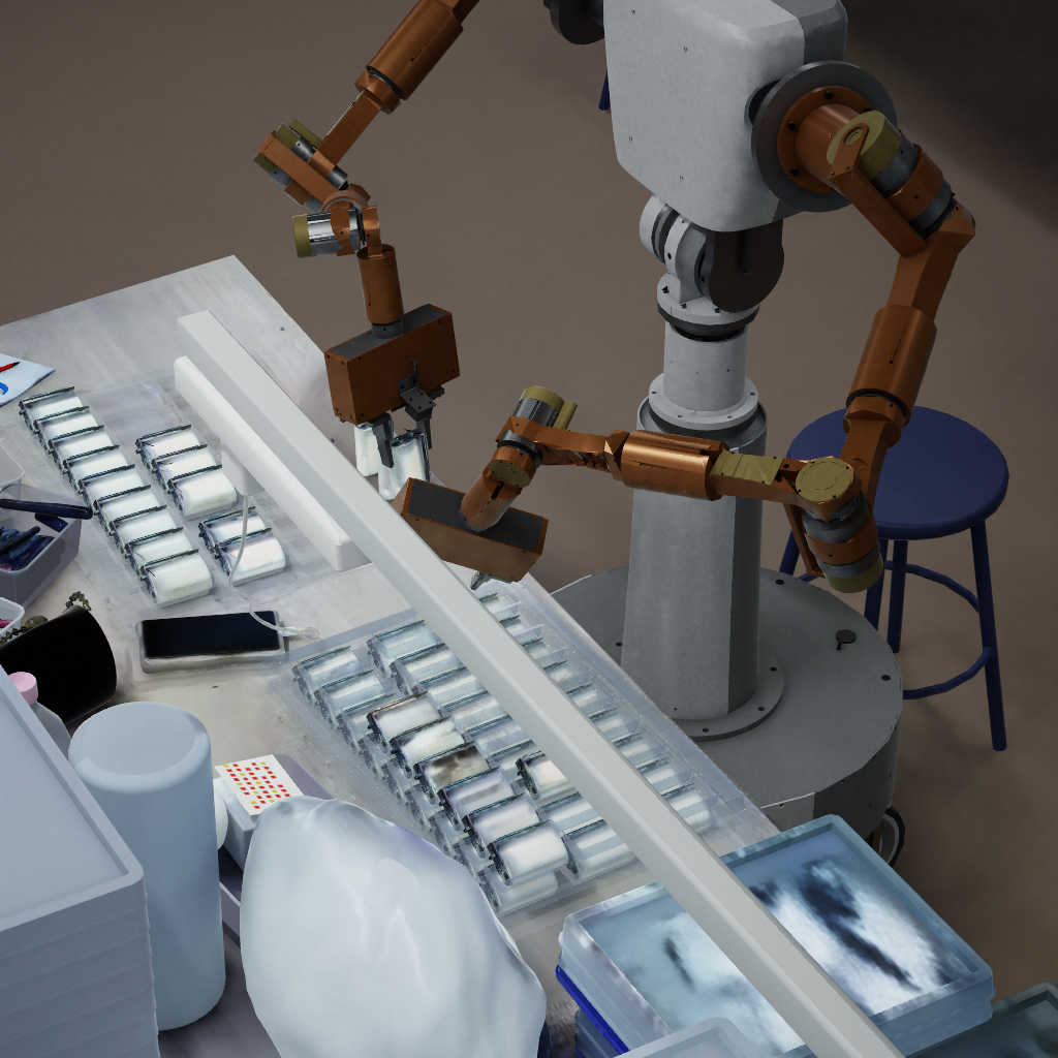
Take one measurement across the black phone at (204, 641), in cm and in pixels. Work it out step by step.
True span ≈ 16.2 cm
Edge pixels: (138, 647), (283, 636)
Span in the image = √((283 − 138)² + (647 − 636)²) = 145 px
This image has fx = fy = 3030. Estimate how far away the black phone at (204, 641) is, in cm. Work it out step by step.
Depth = focal length × true span ÷ span in the image = 3030 × 16.2 ÷ 145 = 338.5 cm
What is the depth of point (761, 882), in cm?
283.8
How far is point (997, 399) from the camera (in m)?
5.227
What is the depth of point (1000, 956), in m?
4.095
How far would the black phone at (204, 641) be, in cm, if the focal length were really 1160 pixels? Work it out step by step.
Depth = focal length × true span ÷ span in the image = 1160 × 16.2 ÷ 145 = 129.6 cm
